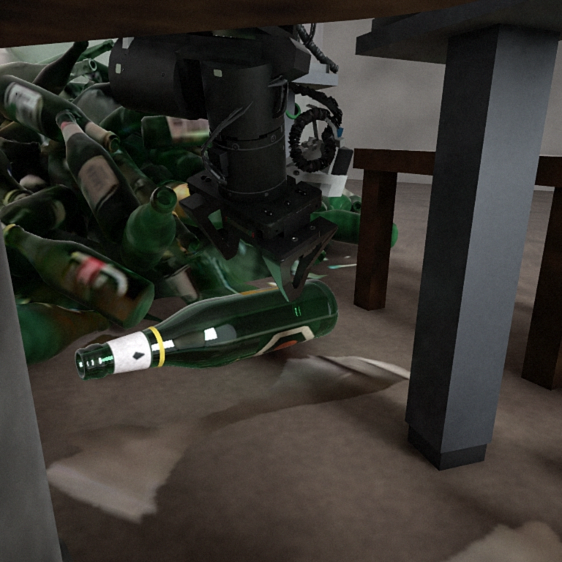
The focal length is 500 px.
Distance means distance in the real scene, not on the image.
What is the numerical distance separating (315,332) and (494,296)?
0.244m

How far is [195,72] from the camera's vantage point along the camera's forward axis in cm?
36.0

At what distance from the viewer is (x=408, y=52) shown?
0.353 m

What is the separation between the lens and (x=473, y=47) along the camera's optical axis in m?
0.283

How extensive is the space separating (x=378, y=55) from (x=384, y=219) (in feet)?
0.944

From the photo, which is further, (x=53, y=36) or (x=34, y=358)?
(x=34, y=358)

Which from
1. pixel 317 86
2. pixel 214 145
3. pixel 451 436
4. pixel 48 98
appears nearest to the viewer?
pixel 451 436

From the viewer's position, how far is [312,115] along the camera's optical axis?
0.406 meters

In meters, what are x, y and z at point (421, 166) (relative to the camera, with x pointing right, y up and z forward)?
(0.153, 0.125, 0.545)

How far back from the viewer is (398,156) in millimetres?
571

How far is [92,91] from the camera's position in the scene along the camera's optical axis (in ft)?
2.896

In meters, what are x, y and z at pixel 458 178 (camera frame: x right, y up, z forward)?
(0.107, 0.061, 0.301)

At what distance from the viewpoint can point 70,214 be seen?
2.326 feet

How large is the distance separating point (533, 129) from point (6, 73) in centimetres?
100.8

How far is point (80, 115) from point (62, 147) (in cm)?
7.2

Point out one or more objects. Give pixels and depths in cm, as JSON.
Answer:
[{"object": "low stool", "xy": [378, 183], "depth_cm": 61.7}]

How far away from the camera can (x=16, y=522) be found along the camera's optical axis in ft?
0.528

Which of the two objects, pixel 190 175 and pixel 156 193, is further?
pixel 190 175
